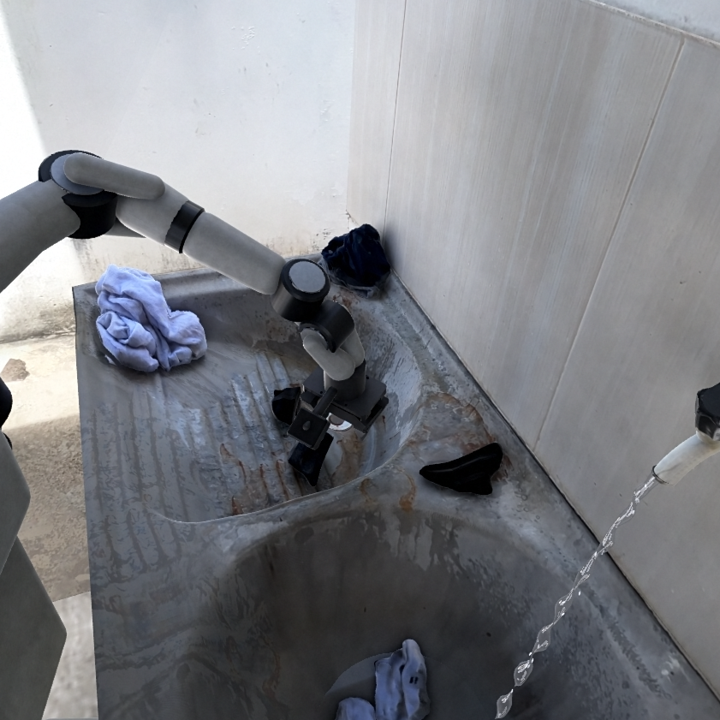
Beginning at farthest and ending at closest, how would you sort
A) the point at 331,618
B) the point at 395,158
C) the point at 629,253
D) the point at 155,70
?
the point at 155,70 > the point at 395,158 > the point at 331,618 > the point at 629,253

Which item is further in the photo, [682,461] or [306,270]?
[306,270]

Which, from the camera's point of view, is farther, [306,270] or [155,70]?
[155,70]

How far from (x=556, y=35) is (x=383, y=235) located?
60.3 centimetres

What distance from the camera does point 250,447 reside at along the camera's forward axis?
103.4cm

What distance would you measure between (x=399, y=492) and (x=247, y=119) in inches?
75.34

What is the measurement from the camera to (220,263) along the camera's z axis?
2.427ft

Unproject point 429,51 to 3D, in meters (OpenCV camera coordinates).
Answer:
(0.104, -0.465, 0.924)

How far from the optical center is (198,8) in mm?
2049

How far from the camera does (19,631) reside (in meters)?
0.678

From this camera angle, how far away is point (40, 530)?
1967 mm

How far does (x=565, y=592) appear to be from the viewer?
79.9 cm

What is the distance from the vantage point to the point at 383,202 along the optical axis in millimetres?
1205

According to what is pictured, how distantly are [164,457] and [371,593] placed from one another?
369 mm

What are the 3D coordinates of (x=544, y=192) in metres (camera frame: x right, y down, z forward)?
(0.221, -0.202, 0.747)

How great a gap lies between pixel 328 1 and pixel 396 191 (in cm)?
145.5

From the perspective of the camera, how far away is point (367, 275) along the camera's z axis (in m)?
1.197
